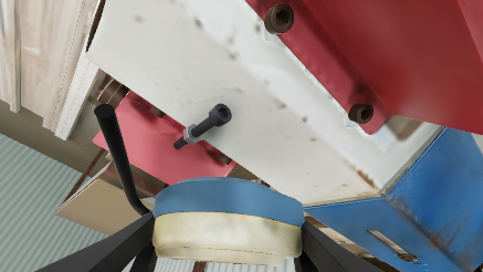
[INFO] fingertip advance needed to reach the black bolt at pixel <214, 116>: 1.0 centimeters
[INFO] side offset from the jaws to the black bolt at pixel <214, 116>: left 0.6 centimeters
[INFO] vertical fingertip jog to the black bolt at pixel <214, 116> in wrist frame: up 5.1 centimeters
